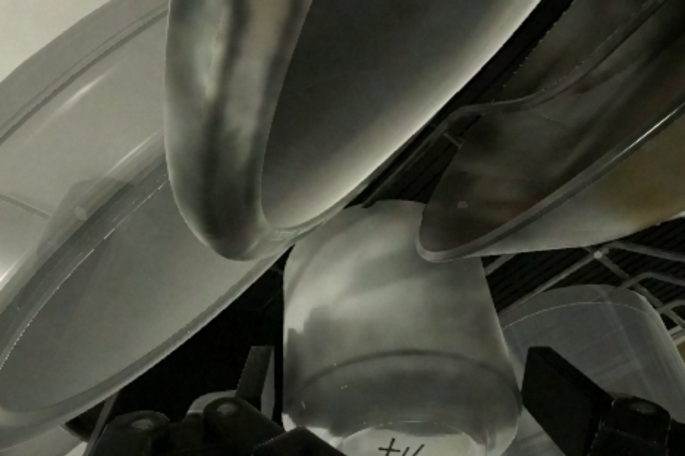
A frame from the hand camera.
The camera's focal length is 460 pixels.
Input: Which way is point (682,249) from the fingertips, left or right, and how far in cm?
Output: right: 19.3 cm
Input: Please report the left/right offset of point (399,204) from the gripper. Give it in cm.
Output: right: 0.4 cm
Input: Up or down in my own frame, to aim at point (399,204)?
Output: up
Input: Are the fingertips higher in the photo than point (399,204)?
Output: no
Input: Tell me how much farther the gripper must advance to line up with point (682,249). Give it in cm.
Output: 11.3 cm
